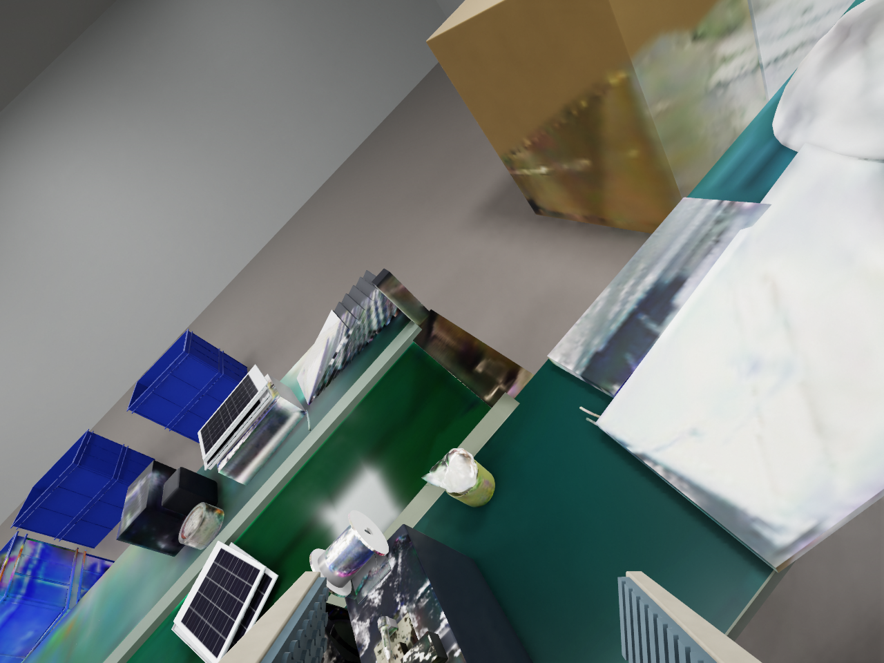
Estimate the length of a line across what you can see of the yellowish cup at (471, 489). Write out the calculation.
True size: about 6.6 cm
Endpoints: (460, 501), (489, 472)
Size in the image = sqrt((489 - 460)^2 + (501 - 472)^2) = 41 px
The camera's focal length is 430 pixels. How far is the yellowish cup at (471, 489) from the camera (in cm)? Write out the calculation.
Distance from the camera = focal length * true size / size in the image = 430 * 6.6 / 41 = 69.2 cm
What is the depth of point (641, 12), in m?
1.229
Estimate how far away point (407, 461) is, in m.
0.895
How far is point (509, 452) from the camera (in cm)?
73.0
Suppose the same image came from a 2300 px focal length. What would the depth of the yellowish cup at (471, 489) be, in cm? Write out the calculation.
Distance from the camera = focal length * true size / size in the image = 2300 * 6.6 / 41 = 370.2 cm
